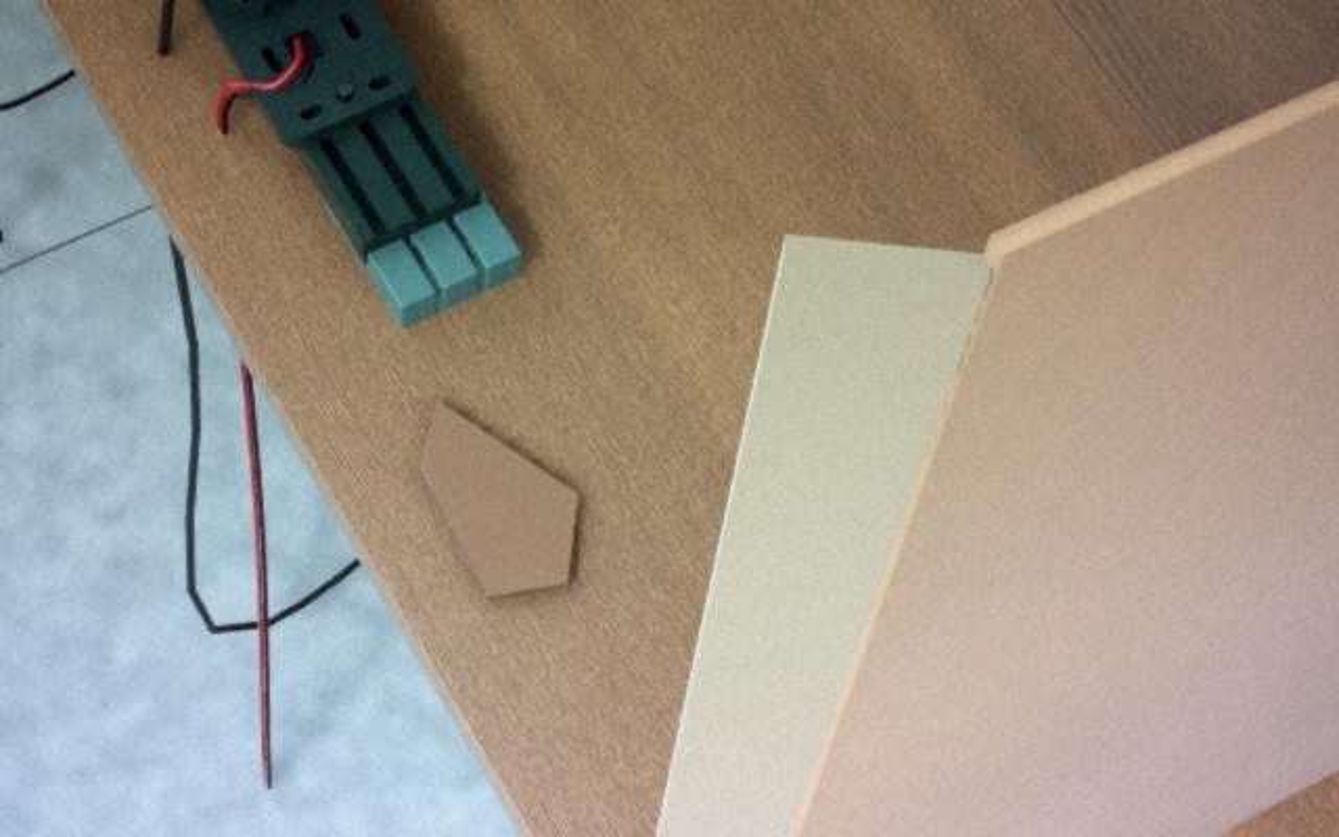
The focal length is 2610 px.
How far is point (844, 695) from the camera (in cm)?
63.7
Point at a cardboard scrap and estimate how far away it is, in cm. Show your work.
Pixel: (515, 515)
Edges: (448, 521), (545, 472)
Size in pixels = sqrt((545 - 448)^2 + (521 - 472)^2) = 109 px
True size: about 4.9 cm
Depth = focal length * true size / size in pixels = 2610 * 4.9 / 109 = 117.3 cm
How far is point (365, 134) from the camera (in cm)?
119.5
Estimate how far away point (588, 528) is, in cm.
113.7
